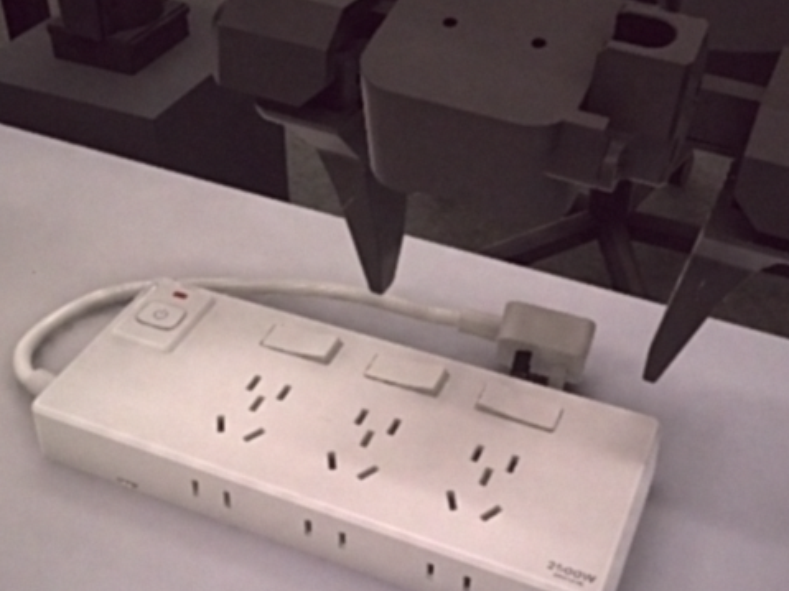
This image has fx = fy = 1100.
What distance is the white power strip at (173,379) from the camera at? The white power strip at (173,379) has a depth from the camera of 405 mm.
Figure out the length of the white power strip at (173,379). The length of the white power strip at (173,379) is about 211 mm.
